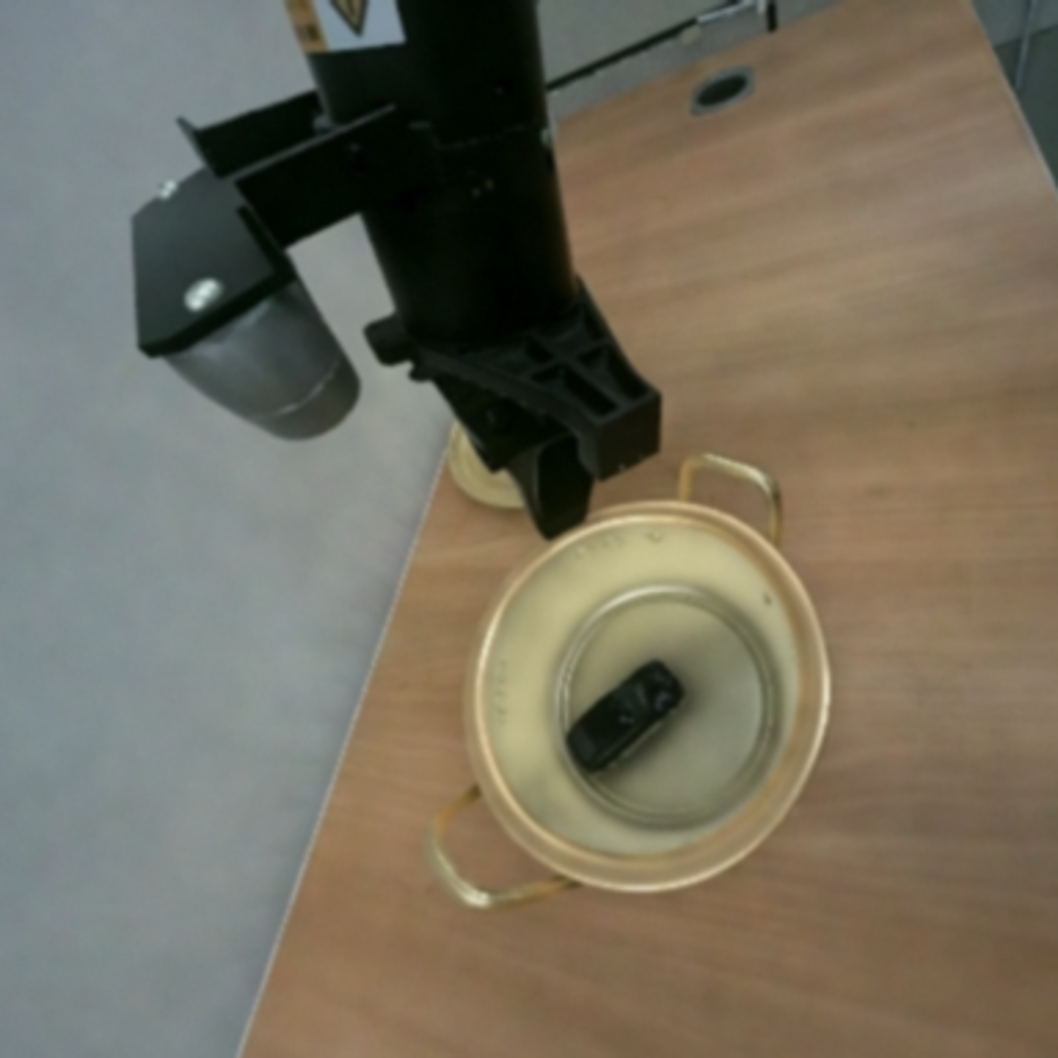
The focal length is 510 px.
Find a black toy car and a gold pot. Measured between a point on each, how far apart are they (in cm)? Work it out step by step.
Black toy car: pixel (651, 690), depth ~ 26.5 cm
Gold pot: pixel (742, 585), depth ~ 25.4 cm
Gap in the image plane ~ 7.1 cm
Depth gap = 26.5 - 25.4 = 1.1 cm
Total distance = sqrt(gap in the image plane**2 + depth gap**2) = sqrt(7.1**2 + 1.1**2) = 7.2 cm
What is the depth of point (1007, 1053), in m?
0.18
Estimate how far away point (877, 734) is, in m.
0.23
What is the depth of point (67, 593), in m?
0.22
